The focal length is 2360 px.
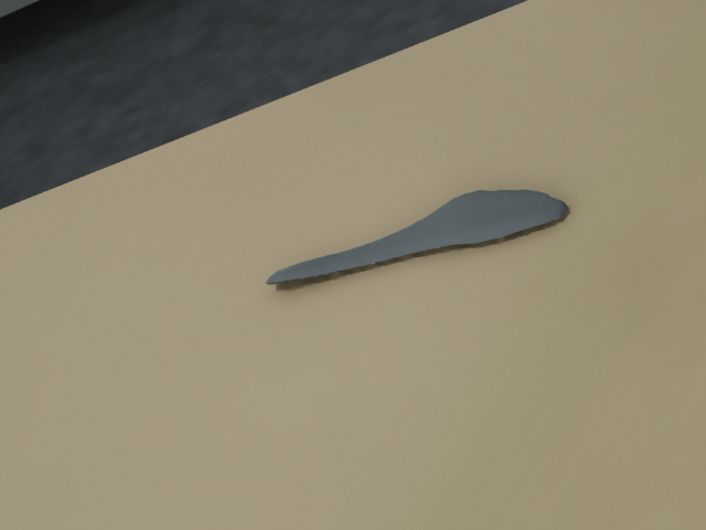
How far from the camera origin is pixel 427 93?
2.192 ft

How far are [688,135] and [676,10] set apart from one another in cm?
6.5

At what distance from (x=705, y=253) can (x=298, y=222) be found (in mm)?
136

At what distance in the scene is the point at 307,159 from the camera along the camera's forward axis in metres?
0.668

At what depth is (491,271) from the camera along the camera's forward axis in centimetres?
58.0

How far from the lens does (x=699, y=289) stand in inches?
21.09

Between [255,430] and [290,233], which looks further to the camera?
[290,233]

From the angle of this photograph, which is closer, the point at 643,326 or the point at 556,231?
the point at 643,326

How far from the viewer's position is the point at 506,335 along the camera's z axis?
1.820 feet

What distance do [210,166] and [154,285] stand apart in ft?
0.185

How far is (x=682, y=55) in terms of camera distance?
2.044 ft

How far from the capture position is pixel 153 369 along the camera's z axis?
612 mm

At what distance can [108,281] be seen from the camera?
2.170 ft

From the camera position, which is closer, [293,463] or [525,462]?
[525,462]

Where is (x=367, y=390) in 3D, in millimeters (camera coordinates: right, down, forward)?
(4, 30, 562)

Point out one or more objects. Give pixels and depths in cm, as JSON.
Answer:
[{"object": "grey knife", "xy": [447, 221], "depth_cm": 59.8}]

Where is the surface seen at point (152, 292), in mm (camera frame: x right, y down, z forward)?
(-55, 7, 645)

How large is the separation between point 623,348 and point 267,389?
3.82 inches
